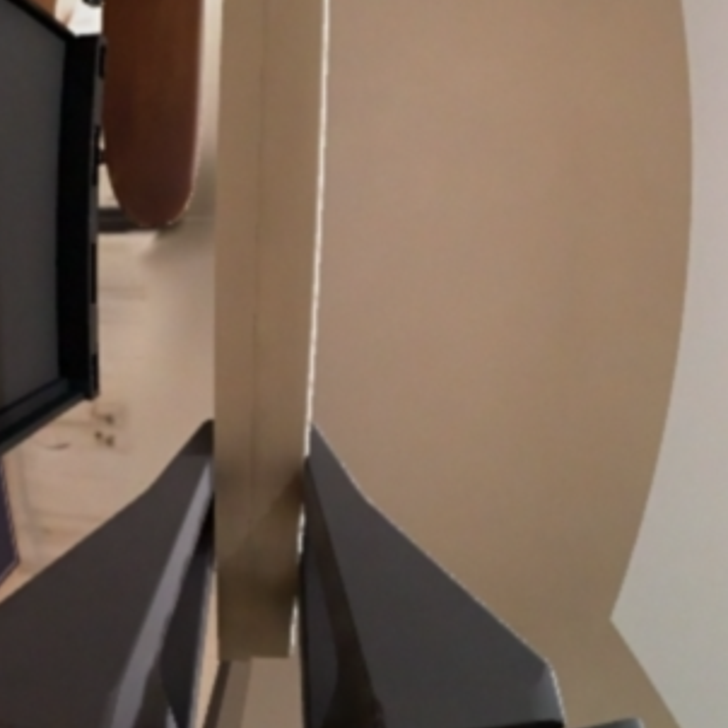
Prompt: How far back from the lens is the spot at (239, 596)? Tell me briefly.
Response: It's 10.4 cm away.

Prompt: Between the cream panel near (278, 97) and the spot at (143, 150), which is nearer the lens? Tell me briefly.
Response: Should be the cream panel near (278, 97).

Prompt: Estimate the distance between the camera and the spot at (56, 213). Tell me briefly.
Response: Estimated at 47.8 cm.

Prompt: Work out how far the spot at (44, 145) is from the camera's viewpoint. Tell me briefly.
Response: Its depth is about 43.2 cm.

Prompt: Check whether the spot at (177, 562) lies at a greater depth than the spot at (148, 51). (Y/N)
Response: N

